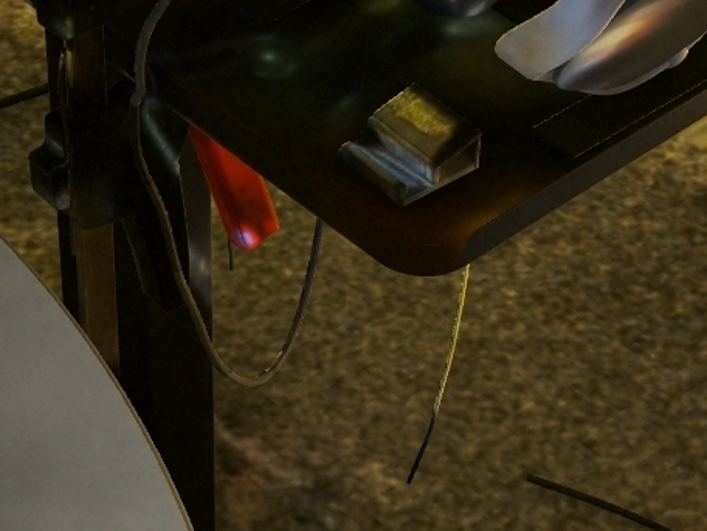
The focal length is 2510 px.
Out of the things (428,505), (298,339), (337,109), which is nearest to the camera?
(337,109)

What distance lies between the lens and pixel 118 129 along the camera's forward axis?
1.14 meters

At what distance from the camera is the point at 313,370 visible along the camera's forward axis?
2.12 meters

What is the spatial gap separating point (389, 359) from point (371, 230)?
1110mm

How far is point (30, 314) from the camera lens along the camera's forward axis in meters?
1.09

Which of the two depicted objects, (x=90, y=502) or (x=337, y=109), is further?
(x=337, y=109)

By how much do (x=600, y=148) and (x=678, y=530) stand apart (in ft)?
3.19

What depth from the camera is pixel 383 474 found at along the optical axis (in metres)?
2.03

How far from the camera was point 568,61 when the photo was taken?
99.4 cm

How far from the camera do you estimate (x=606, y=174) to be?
107.4 centimetres

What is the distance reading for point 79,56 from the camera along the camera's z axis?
1.11m

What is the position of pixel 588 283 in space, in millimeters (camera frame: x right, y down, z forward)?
(207, 16, 2210)

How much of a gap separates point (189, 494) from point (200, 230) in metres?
0.20

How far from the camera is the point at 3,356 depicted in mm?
1074

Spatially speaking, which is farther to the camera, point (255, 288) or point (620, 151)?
point (255, 288)

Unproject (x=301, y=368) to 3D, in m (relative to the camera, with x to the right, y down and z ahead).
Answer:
(-0.044, 0.087, 2.119)

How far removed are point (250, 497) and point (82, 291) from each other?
829 millimetres

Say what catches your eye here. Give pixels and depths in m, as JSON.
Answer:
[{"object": "cord", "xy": [163, 6], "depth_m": 1.089}, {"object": "metal bracket", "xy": [419, 165], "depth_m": 1.035}, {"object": "dark flat stand", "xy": [647, 97], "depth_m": 1.084}, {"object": "white curved shell", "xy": [591, 55], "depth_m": 1.002}]
